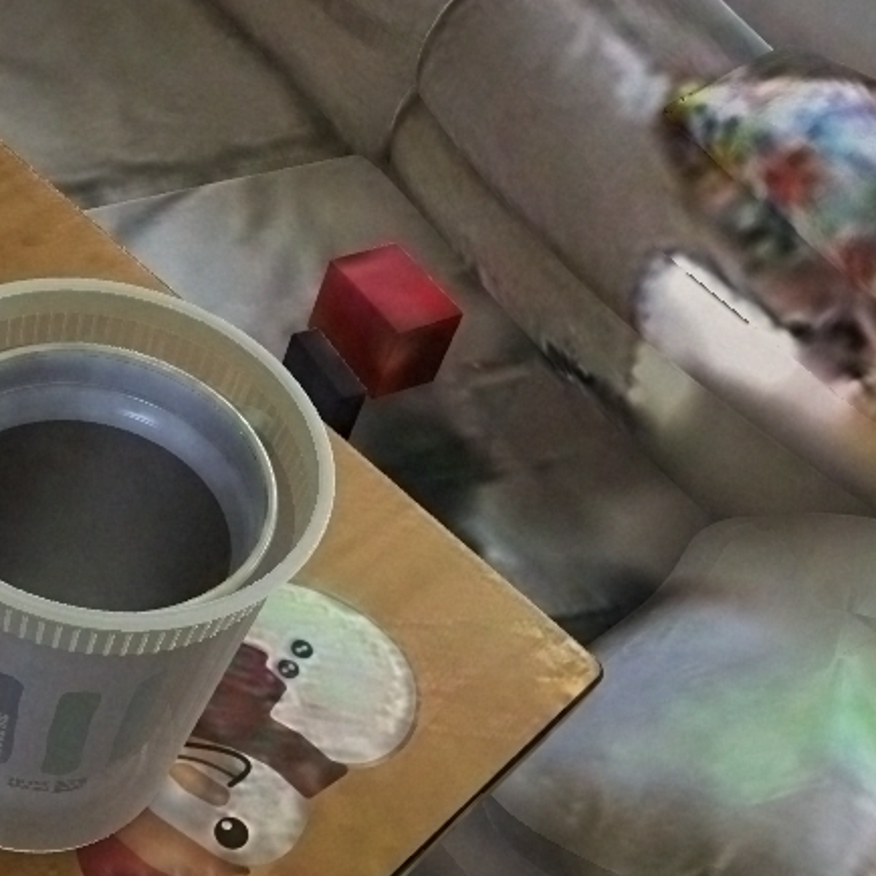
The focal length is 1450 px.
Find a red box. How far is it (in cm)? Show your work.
Location: (392, 332)
Endpoints: (331, 258), (435, 376)
Apparent span = sqrt((435 - 331)^2 + (376 - 258)^2) = 157 px
Physical span: about 16.9 cm
Distance from the camera = focal length * physical span / apparent span = 1450 * 16.9 / 157 = 156.1 cm
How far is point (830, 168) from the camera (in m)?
1.426
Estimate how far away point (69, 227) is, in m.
0.632
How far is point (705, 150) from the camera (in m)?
1.522
